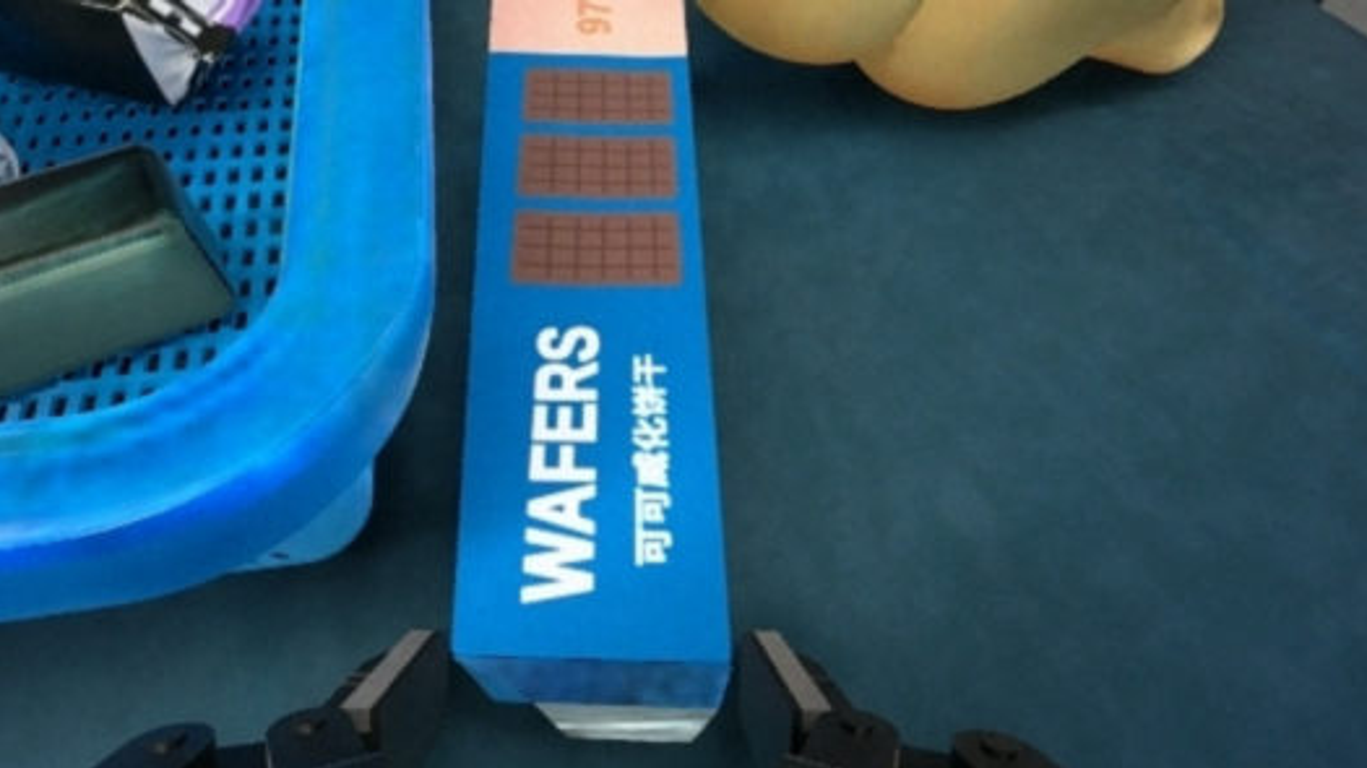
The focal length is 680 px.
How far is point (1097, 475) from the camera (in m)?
0.18
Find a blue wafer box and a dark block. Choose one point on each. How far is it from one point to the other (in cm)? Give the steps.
Blue wafer box: at (615, 532), depth: about 11.6 cm
Dark block: at (1, 298), depth: about 15.7 cm
Offset in the image plane: about 15.0 cm
Depth offset = 15.7 - 11.6 = 4.1 cm
Straight-line distance = sqrt(offset in the image plane^2 + depth offset^2) = sqrt(15.0^2 + 4.1^2) = 15.6 cm
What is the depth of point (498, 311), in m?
0.14
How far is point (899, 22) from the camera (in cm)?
19.6
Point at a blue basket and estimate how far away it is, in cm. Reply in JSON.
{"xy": [347, 287], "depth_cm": 7.4}
